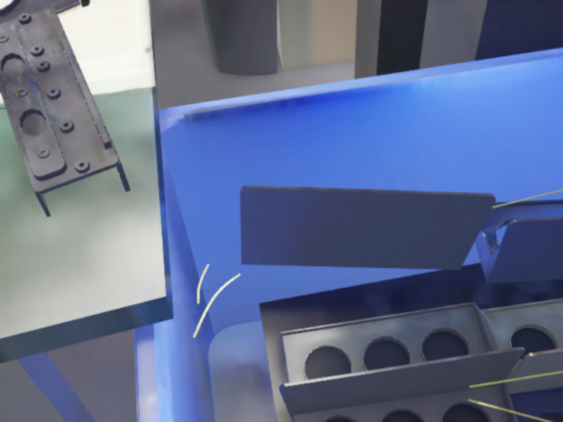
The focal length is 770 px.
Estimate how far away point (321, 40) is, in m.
1.47
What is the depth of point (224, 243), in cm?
67.0
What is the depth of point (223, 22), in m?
1.40
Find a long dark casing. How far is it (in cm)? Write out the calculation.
Position in the image: (60, 124)
Edges: (11, 124), (92, 96)
Span in the image = sqrt((92 - 11)**2 + (124 - 96)**2) = 86 px
Physical span ~ 4.8 cm
Depth = focal length * physical span / span in the image = 770 * 4.8 / 86 = 43.0 cm
